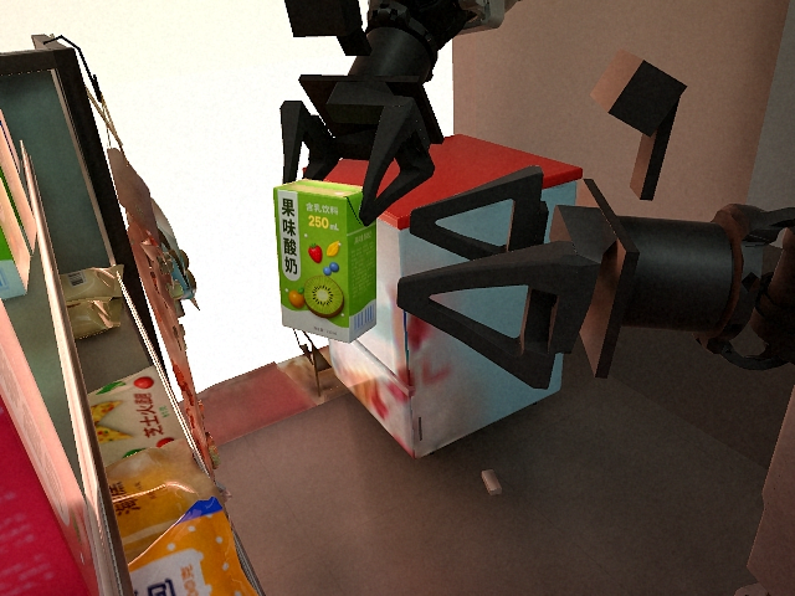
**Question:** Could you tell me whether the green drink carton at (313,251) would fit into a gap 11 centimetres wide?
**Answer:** yes

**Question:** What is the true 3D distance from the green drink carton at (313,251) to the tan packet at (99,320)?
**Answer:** around 32.8 centimetres

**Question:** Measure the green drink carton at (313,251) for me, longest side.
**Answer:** around 11.4 centimetres

